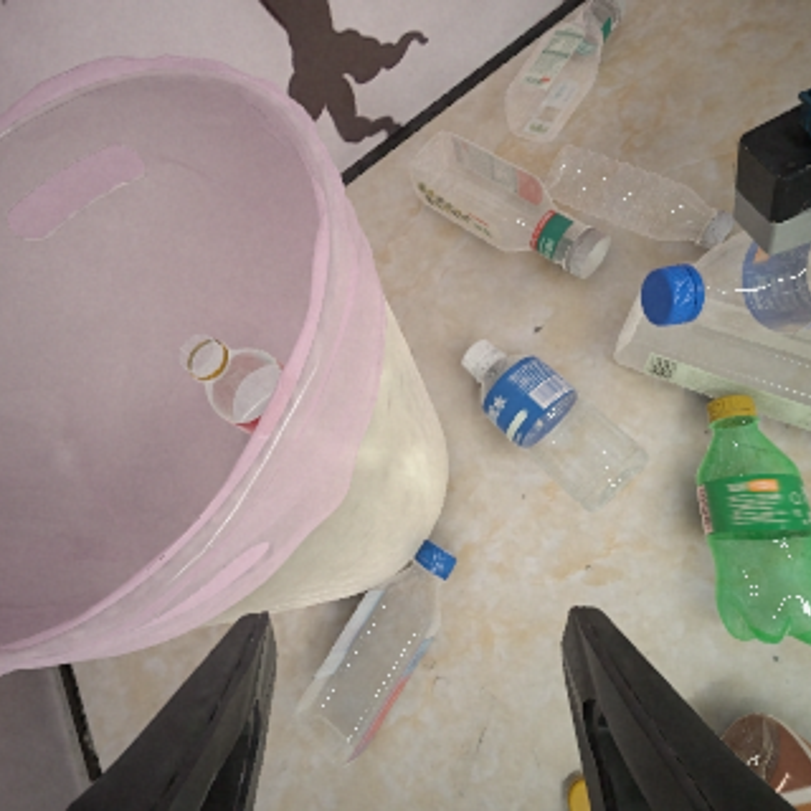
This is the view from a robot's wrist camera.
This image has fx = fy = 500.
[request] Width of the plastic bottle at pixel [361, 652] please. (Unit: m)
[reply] 0.056 meters wide.
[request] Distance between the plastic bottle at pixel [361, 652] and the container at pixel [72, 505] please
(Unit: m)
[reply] Around 0.212 meters, point to point.
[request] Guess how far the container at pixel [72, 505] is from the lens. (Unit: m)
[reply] The camera is 0.310 meters from the container at pixel [72, 505].
